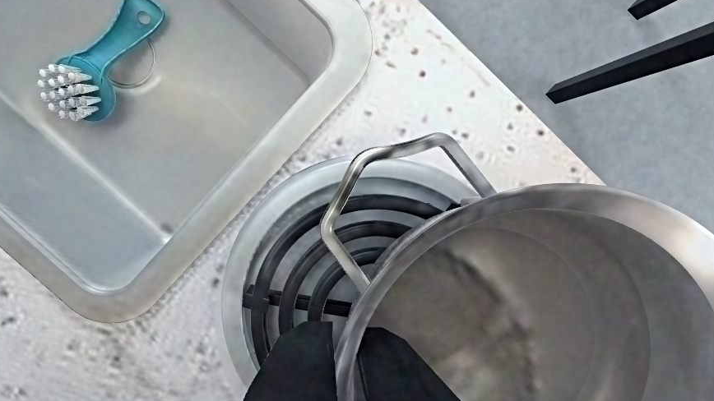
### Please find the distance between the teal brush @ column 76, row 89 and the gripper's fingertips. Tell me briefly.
0.201 m in a straight line.

